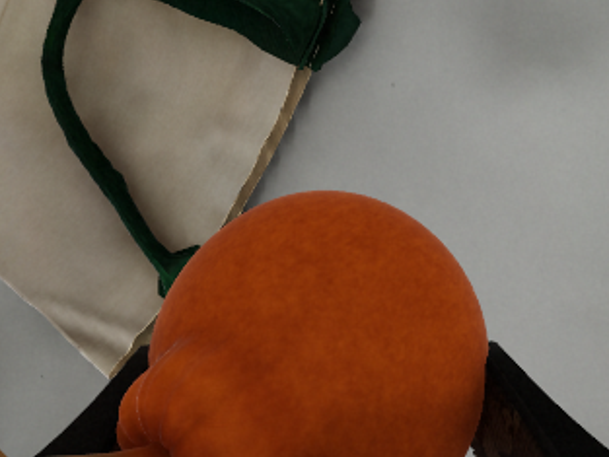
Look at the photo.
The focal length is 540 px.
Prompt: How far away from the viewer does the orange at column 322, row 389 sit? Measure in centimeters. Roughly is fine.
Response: 9 cm.

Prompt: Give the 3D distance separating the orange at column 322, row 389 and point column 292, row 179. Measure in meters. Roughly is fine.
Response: 0.24 m.

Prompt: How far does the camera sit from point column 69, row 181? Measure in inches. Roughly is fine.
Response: 14 in.

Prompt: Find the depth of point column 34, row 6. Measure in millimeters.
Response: 382 mm.

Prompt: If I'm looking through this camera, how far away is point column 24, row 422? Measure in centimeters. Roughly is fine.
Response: 41 cm.

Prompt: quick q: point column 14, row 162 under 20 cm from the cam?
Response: No.

